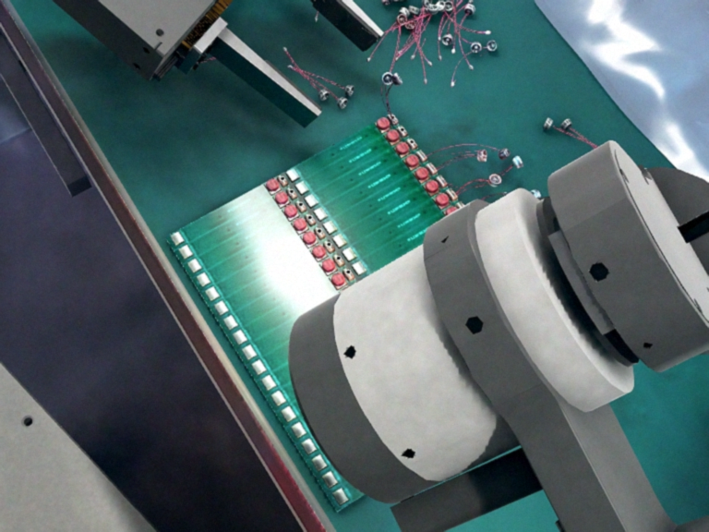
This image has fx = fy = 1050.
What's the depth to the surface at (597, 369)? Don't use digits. Two hundred fifty millimetres
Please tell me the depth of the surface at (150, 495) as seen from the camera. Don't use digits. One thousand three hundred sixty-five millimetres
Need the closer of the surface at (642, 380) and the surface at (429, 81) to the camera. The surface at (642, 380)
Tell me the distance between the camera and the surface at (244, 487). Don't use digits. One thousand three hundred sixty-eight millimetres
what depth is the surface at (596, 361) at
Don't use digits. Two hundred fifty-three millimetres
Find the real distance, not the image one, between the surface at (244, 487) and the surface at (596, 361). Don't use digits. One thousand one hundred sixty-four millimetres
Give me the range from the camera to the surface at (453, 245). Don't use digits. Two hundred sixty millimetres
